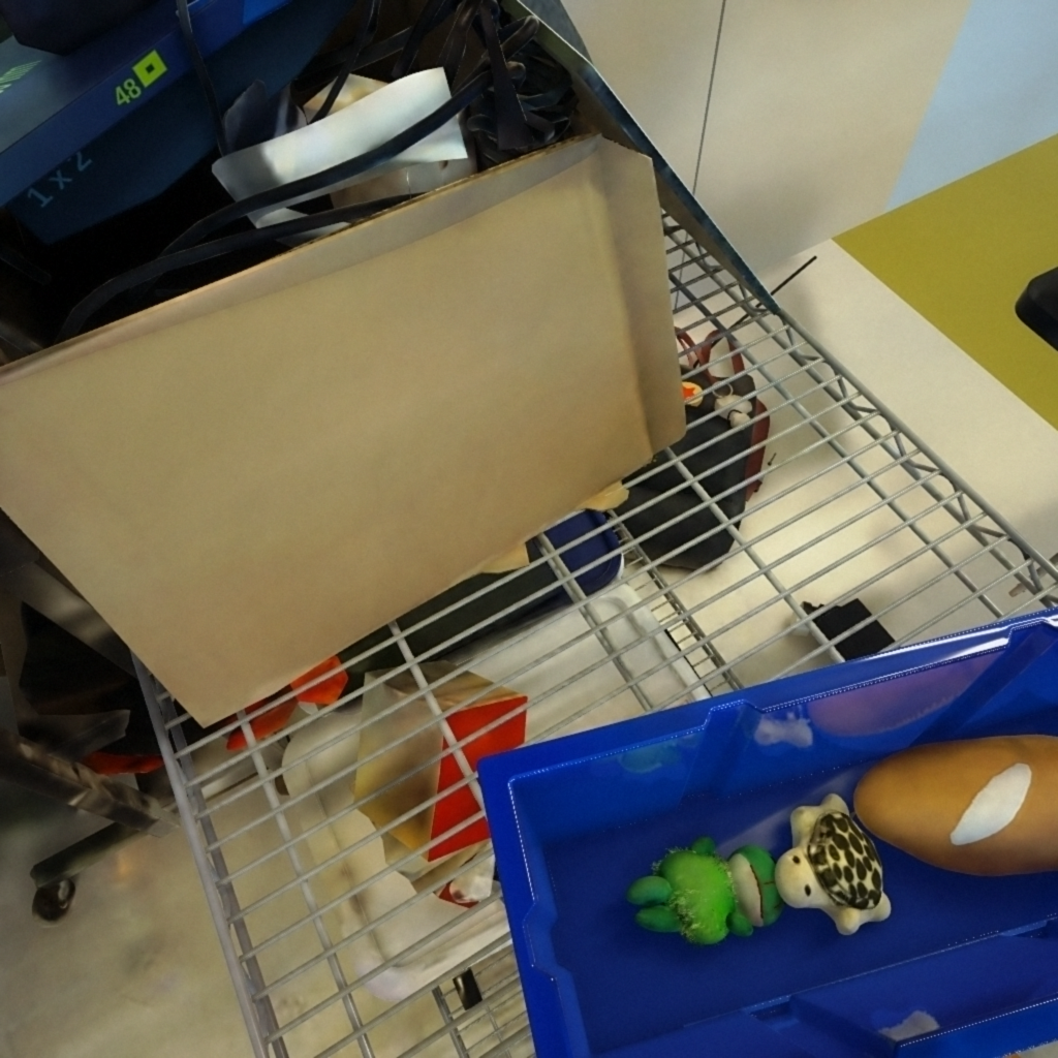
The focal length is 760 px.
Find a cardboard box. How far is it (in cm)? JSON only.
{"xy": [280, 532], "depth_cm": 42.3}
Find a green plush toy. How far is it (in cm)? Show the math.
Pixel: (692, 875)
Edge pixels: (643, 906), (774, 874)
Apparent span = √((774 - 643)² + (906 - 874)²) = 135 px
Real span ≈ 6.5 cm
Depth = focal length × real span / apparent span = 760 × 6.5 / 135 = 36.6 cm
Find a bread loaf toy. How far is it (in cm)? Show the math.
Pixel: (988, 802)
Edge pixels: (955, 741), (955, 871)
Apparent span = 871 - 741 = 130 px
Real span ≈ 6.1 cm
Depth = focal length × real span / apparent span = 760 × 6.1 / 130 = 35.7 cm
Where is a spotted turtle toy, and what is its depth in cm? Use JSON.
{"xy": [828, 866], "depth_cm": 36.2}
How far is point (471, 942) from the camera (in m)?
0.766
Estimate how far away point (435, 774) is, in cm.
58.4
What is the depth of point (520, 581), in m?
0.921
